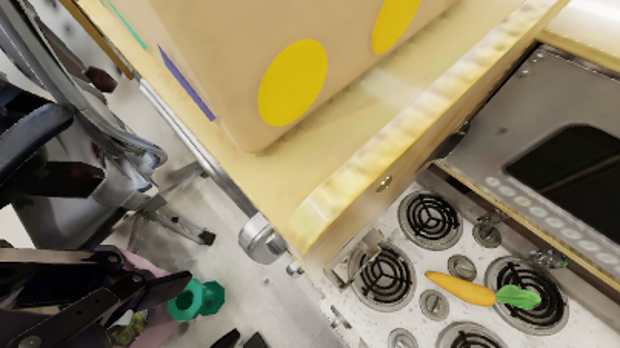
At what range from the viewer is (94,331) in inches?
4.00

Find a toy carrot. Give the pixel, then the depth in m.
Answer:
(450,282), 0.459 m

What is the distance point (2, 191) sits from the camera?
1.408 ft

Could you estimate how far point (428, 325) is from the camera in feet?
1.478

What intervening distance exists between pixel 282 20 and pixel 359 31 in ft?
0.138

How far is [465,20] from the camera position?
0.479 ft

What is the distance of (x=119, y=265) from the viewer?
0.446 feet

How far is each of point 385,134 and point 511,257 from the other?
0.576 meters

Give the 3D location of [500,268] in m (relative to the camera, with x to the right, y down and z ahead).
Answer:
(0.375, 0.187, 0.488)

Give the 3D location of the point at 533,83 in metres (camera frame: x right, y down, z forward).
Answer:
(0.179, -0.073, 0.199)

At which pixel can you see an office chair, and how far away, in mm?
[108,173], 659 mm

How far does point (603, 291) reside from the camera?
0.466 m

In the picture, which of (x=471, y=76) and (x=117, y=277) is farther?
(x=117, y=277)

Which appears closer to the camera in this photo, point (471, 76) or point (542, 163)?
point (471, 76)

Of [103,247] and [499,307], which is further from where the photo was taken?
[103,247]

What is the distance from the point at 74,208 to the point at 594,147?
0.983 m

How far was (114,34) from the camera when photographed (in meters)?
0.156

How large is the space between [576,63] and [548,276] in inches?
19.13

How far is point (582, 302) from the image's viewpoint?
1.524 feet
